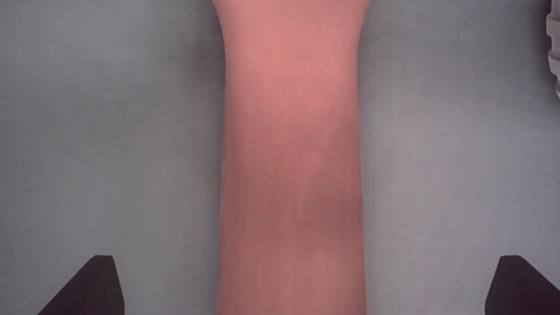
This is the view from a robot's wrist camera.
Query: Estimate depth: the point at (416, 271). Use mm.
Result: 153
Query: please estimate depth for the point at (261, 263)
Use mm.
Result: 112
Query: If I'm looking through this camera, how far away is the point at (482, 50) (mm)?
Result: 136
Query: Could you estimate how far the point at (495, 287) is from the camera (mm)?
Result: 103
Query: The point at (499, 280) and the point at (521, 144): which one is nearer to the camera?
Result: point at (499, 280)
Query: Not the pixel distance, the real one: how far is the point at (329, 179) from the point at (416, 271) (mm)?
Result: 56
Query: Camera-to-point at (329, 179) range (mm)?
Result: 110
